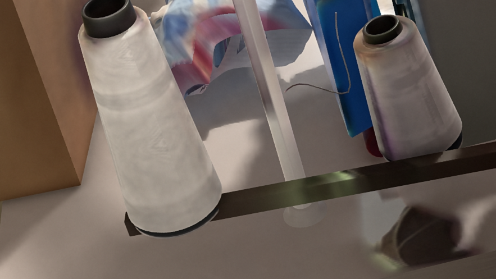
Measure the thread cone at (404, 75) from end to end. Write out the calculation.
Real span: about 10.6 cm
Edges: (389, 14), (425, 154)
Span in the image = sqrt((425 - 389)^2 + (154 - 14)^2) = 145 px
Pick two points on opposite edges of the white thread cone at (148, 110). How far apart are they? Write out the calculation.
Real span: about 6.1 cm
Edges: (102, 124), (184, 101)
Span in the image = sqrt((184 - 102)^2 + (124 - 101)^2) = 85 px
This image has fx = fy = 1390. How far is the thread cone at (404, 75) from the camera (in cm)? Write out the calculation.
Depth = focal length * real span / span in the image = 1390 * 10.6 / 145 = 101.6 cm
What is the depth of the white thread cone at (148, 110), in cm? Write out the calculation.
Depth = focal length * real span / span in the image = 1390 * 6.1 / 85 = 99.8 cm
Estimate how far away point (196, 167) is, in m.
1.005
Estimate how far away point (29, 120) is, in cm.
118.3
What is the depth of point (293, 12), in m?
1.217
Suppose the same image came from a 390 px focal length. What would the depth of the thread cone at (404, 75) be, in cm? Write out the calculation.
Depth = focal length * real span / span in the image = 390 * 10.6 / 145 = 28.5 cm
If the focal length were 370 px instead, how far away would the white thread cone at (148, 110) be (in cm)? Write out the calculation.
Depth = focal length * real span / span in the image = 370 * 6.1 / 85 = 26.6 cm
